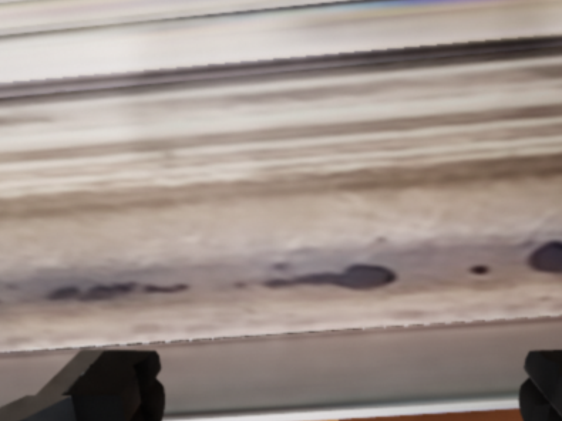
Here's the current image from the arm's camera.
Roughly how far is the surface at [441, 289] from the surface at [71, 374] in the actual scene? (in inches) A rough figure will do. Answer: Approx. 7 inches
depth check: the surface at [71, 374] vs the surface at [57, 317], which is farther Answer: The surface at [57, 317]
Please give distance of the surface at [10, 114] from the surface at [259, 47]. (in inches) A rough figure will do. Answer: Approx. 4 inches
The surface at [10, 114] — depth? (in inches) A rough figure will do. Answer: Approx. 8 inches
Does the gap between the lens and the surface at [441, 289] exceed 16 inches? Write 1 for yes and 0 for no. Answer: 0
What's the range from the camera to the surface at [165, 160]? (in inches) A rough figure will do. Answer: Approx. 8 inches
